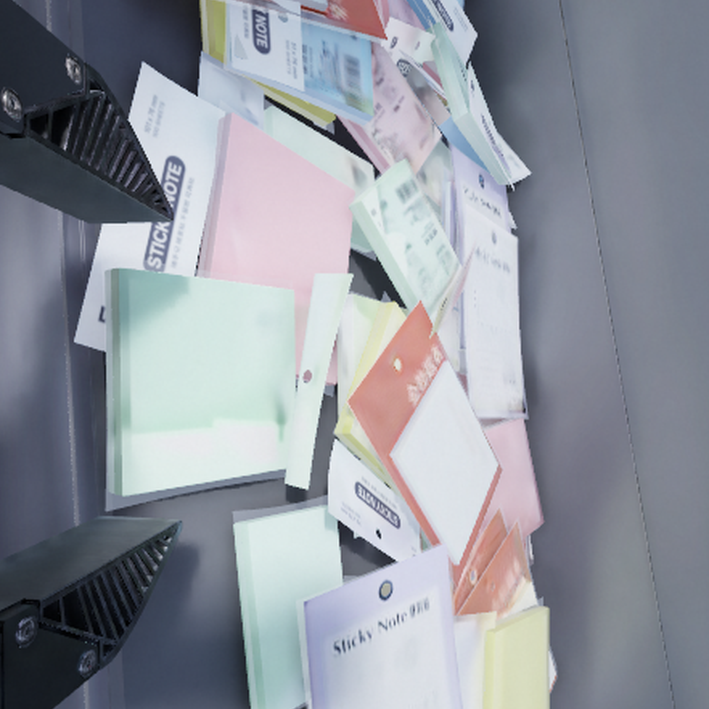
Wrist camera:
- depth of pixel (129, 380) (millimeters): 202
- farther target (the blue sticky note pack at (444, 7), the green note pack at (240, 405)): blue sticky note pack
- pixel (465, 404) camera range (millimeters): 332
